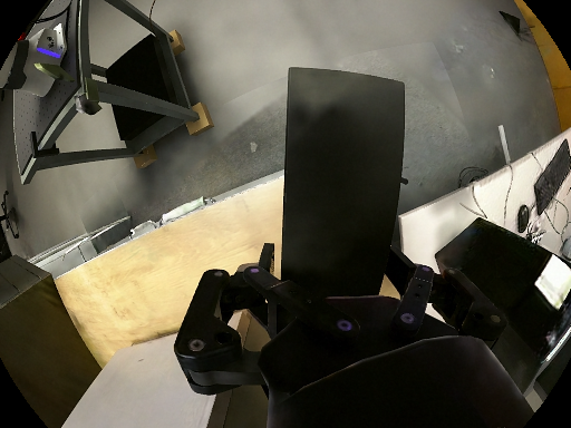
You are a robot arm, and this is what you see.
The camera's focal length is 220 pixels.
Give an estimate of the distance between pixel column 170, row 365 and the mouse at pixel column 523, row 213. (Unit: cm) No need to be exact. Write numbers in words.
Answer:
One hundred four centimetres
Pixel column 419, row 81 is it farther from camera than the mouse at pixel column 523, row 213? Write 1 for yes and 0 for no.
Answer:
1
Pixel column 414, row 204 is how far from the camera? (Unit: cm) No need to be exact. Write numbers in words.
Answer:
One hundred fifteen centimetres
